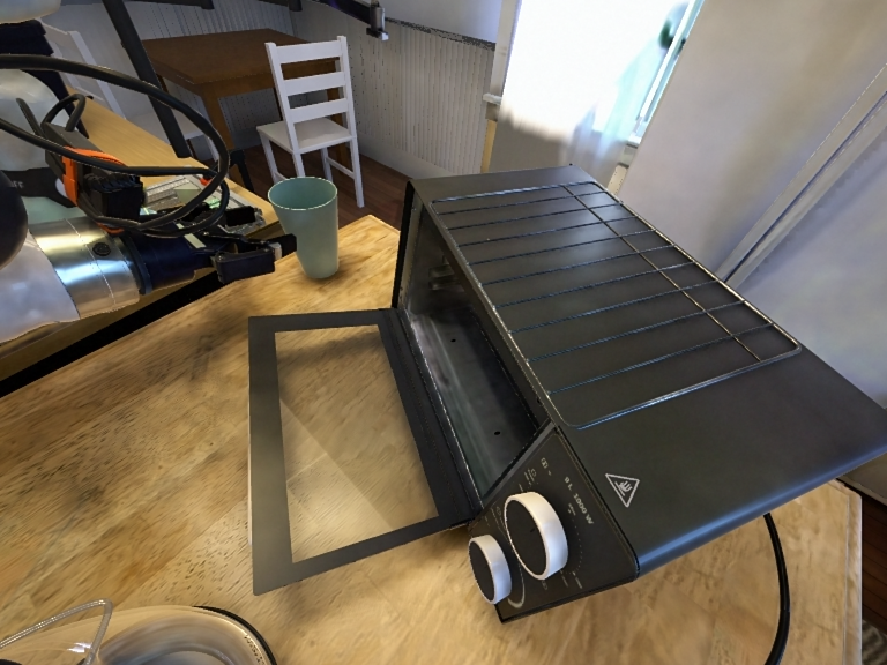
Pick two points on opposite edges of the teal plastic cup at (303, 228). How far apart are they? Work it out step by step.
Actual span ≈ 13.8 cm
Edge pixels: (301, 176), (305, 273)
Span in the image = sqrt((305 - 301)^2 + (273 - 176)^2) = 97 px
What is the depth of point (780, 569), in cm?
28.9
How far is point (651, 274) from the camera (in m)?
0.29
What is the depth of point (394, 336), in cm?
45.1
